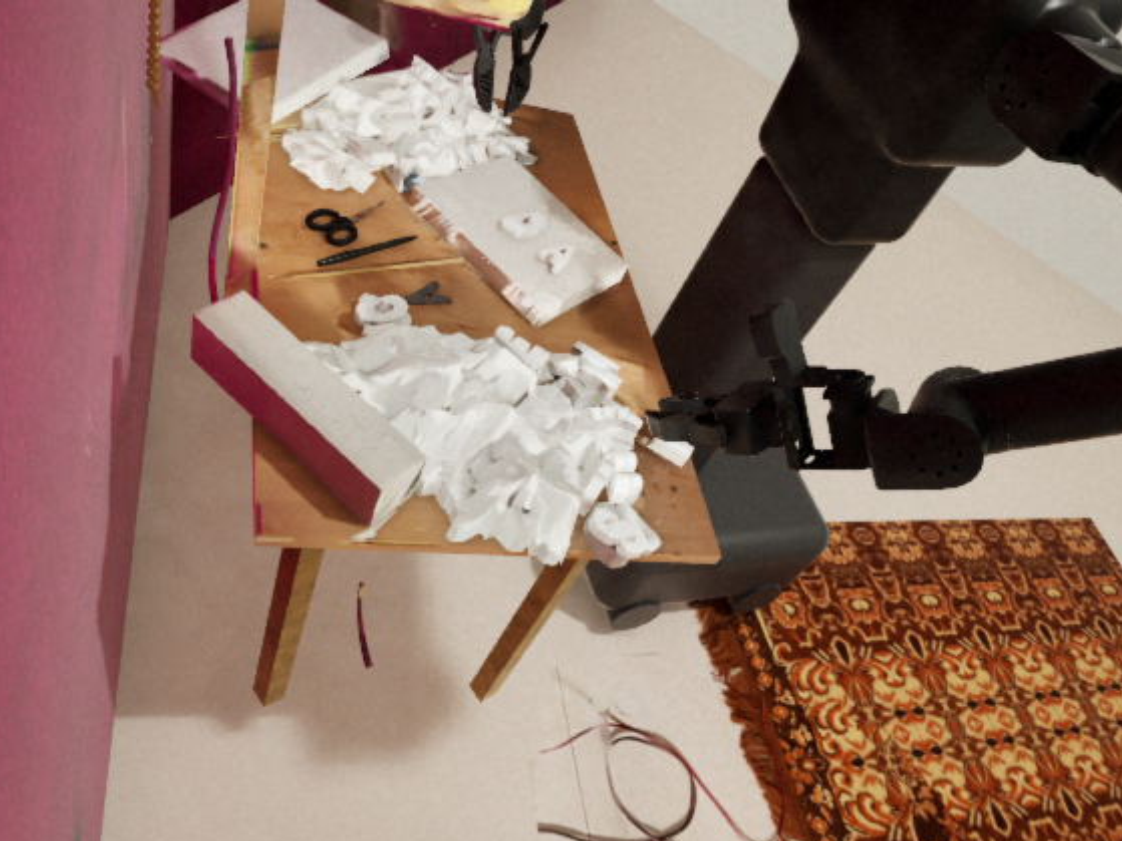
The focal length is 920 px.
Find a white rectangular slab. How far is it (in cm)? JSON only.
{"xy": [476, 207], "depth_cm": 121.2}
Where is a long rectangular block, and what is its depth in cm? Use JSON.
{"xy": [265, 392], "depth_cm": 89.0}
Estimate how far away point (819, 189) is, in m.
1.145
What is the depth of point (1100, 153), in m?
0.838
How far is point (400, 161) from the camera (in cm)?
124.1
